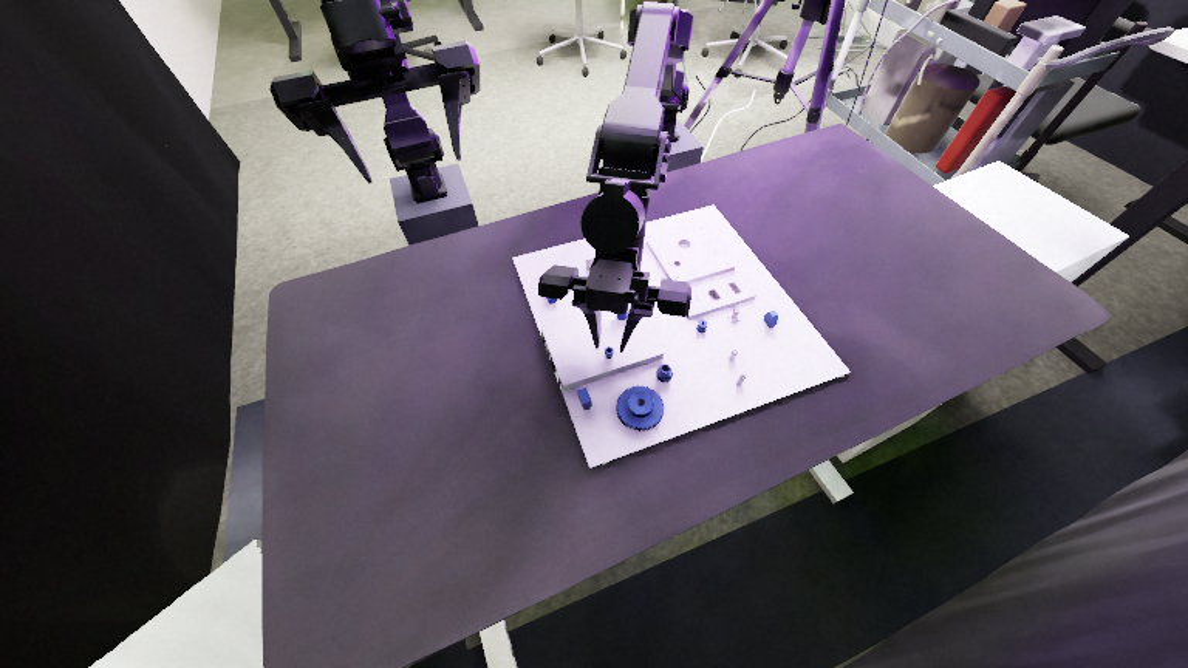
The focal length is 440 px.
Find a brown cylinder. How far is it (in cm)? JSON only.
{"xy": [941, 99], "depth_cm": 143.5}
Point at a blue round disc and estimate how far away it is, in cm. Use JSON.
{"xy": [641, 407], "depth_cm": 56.4}
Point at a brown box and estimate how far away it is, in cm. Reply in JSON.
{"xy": [1001, 17], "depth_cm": 124.6}
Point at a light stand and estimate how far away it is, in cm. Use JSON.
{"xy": [812, 14], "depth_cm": 94.8}
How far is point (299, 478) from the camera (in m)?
0.54
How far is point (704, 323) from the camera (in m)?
0.65
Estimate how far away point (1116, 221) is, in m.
1.41
